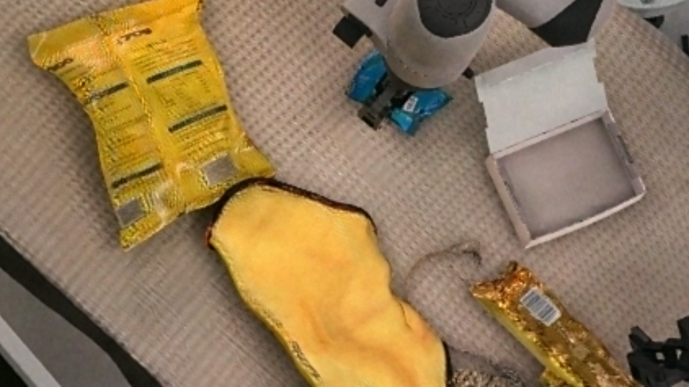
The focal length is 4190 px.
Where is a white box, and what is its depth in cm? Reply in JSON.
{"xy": [557, 165], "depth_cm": 416.8}
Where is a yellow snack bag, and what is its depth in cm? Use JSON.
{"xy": [144, 111], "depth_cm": 410.0}
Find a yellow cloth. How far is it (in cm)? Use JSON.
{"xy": [311, 253], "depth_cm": 410.0}
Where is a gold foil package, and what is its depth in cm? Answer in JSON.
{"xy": [551, 330], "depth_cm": 407.2}
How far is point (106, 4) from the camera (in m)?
4.18
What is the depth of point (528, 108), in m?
4.12
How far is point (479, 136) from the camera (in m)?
4.17
